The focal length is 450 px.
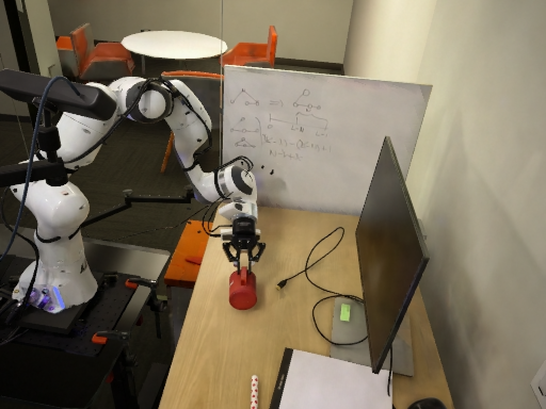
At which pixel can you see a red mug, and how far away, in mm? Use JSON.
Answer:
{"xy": [244, 287], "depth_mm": 1323}

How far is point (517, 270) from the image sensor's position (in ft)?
3.533

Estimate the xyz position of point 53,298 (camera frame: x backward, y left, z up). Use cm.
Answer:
(-122.1, 59.5, -25.6)

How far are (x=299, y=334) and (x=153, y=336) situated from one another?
3.671 ft

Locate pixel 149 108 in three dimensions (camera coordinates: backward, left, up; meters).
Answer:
(-1.081, 0.296, 0.232)

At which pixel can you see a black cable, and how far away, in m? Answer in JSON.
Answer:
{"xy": [279, 284], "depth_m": 1.445}

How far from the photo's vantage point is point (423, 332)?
1.341 m

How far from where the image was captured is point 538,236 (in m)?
1.007

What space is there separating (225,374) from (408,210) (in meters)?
0.634

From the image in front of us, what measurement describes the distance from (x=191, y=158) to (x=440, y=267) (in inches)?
37.07

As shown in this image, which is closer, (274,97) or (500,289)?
(500,289)

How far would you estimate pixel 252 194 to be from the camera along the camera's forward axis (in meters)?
1.455

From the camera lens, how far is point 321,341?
1284 mm

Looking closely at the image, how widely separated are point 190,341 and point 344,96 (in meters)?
0.973

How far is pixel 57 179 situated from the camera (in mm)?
592

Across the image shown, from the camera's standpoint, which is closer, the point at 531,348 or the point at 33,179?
the point at 33,179

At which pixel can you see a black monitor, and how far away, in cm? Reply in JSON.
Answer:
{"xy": [391, 246], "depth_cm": 102.3}

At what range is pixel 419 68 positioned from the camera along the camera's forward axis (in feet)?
7.066

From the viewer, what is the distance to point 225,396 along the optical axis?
1117 millimetres

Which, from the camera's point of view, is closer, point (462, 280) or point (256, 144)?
point (462, 280)
